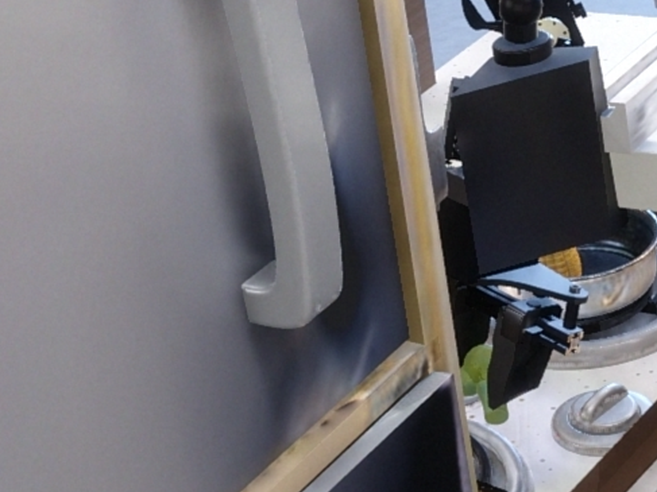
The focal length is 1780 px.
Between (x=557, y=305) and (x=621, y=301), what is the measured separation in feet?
0.56

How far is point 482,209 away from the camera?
2.072 feet

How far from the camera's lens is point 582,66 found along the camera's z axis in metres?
0.62

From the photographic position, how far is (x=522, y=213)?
63.6 cm

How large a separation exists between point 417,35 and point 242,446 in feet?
2.47

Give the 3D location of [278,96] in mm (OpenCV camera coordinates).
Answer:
(-15, -45, 539)

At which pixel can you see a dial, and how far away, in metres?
(588, 409), 0.897 metres

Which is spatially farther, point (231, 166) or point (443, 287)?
point (443, 287)

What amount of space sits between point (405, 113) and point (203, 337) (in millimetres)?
121

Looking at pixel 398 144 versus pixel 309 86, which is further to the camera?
pixel 398 144

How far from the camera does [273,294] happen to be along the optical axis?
0.58 m

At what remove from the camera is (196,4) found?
0.55 metres

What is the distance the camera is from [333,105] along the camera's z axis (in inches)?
24.29

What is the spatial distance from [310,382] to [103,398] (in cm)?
10.8

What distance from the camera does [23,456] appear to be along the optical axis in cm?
51.9

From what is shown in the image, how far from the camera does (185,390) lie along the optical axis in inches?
22.64

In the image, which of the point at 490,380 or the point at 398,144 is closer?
the point at 398,144

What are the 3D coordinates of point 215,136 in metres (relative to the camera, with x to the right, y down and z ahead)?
(-0.036, -0.035, 0.568)
